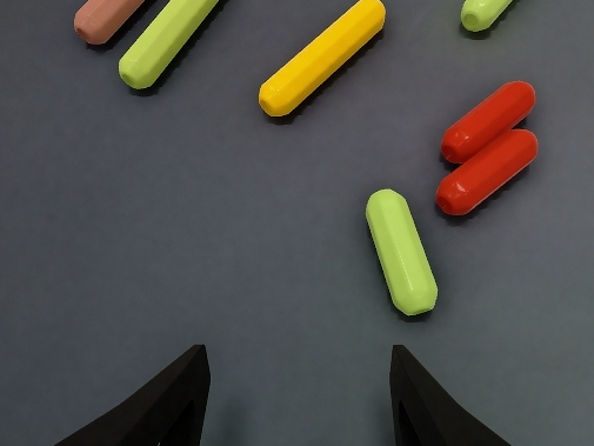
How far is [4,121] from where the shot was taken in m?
0.232

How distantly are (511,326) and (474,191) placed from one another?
0.193 feet

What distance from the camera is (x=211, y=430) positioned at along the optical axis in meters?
0.163

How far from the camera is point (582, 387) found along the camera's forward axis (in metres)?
0.159

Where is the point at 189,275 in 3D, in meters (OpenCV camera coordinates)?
(-0.047, 0.024, 0.190)

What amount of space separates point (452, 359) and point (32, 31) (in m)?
0.285

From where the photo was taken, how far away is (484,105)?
0.197m

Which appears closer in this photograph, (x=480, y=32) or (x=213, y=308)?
(x=213, y=308)

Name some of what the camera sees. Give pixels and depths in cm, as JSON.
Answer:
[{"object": "red stick", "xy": [511, 94], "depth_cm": 19.6}, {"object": "yellow stick", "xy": [358, 28], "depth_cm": 22.3}, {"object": "lime green stick", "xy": [380, 210], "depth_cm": 17.8}]

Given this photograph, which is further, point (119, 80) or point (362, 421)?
point (119, 80)

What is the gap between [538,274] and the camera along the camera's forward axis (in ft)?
0.586

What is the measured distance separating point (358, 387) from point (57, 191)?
0.168m

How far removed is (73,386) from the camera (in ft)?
0.570

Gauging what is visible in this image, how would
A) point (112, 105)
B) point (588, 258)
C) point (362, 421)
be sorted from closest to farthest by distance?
1. point (362, 421)
2. point (588, 258)
3. point (112, 105)

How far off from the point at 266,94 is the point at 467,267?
0.407ft

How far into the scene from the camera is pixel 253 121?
0.222 m

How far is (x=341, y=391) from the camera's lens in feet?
0.542

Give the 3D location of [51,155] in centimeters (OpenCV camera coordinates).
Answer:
(-12.2, -3.3, 22.1)
